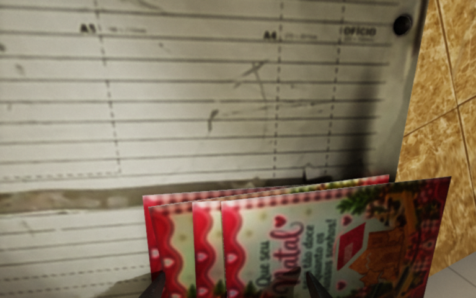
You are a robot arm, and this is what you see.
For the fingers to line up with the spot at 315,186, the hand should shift 4.8 centimetres right.
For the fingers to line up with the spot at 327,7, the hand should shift 4.7 centimetres right.
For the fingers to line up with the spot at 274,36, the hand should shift 2.0 centimetres right.
